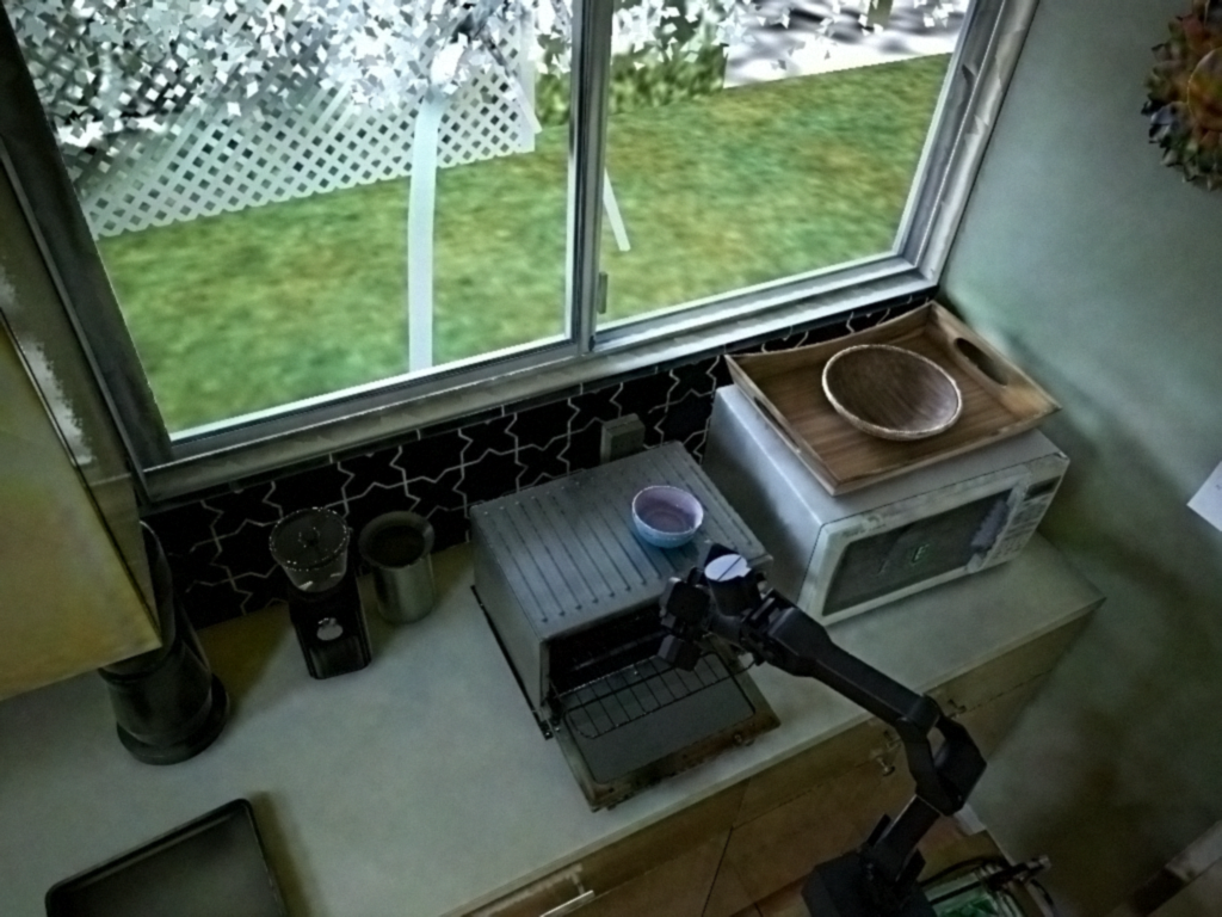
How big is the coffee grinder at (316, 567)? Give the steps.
Real span ≈ 30.0 cm
Edges: (301, 509), (344, 674)
Apparent span = sqrt((344 - 301)^2 + (674 - 509)^2) = 171 px
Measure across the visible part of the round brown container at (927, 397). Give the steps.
Real span ≈ 25.0 cm
Edges: (822, 375), (961, 410)
Apparent span = sqrt((961 - 822)^2 + (410 - 375)^2) = 143 px
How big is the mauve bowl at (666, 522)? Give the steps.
Real span ≈ 11.4 cm
Edges: (633, 512), (702, 512)
Apparent span = 702 - 633 = 69 px
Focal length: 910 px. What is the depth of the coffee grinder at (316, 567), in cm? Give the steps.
Depth = focal length * real span / apparent span = 910 * 30.0 / 171 = 159.6 cm
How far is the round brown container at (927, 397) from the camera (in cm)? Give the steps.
Depth = focal length * real span / apparent span = 910 * 25.0 / 143 = 159.1 cm
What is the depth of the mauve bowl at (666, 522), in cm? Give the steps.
Depth = focal length * real span / apparent span = 910 * 11.4 / 69 = 150.3 cm
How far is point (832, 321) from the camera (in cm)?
188.8
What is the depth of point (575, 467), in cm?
181.9
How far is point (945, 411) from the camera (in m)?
1.65
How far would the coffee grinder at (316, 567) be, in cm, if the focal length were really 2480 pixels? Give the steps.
Depth = focal length * real span / apparent span = 2480 * 30.0 / 171 = 435.1 cm
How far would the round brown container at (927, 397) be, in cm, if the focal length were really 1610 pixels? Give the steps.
Depth = focal length * real span / apparent span = 1610 * 25.0 / 143 = 281.5 cm
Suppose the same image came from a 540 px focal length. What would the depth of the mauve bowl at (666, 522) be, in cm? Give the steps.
Depth = focal length * real span / apparent span = 540 * 11.4 / 69 = 89.2 cm
